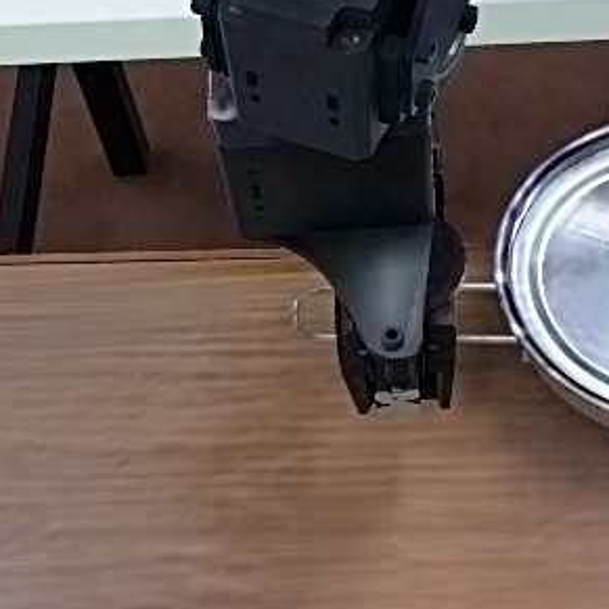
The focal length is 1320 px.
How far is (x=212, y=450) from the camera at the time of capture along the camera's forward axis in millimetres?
387

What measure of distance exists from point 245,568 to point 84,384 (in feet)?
0.266

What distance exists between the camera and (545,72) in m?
1.352

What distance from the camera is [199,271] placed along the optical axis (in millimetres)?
423

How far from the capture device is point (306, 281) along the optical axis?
416mm

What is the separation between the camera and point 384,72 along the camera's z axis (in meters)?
0.244

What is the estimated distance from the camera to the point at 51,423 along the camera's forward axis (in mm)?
398

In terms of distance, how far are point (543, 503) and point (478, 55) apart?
3.480 ft

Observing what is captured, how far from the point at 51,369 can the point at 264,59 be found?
18.9 cm

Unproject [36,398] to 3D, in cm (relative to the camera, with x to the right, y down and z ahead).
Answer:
(-8.2, 2.9, 40.4)

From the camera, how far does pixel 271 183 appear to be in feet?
0.975

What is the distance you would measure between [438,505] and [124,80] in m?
0.952

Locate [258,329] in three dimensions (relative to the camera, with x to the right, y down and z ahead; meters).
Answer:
(-0.014, 0.008, 0.408)

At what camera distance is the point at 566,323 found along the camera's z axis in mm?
374

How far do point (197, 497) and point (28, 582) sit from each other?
0.053m

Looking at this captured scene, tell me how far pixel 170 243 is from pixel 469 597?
96.1 centimetres

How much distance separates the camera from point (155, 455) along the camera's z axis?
1.274 ft

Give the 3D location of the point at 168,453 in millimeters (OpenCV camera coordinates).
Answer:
(-40, 44, 388)
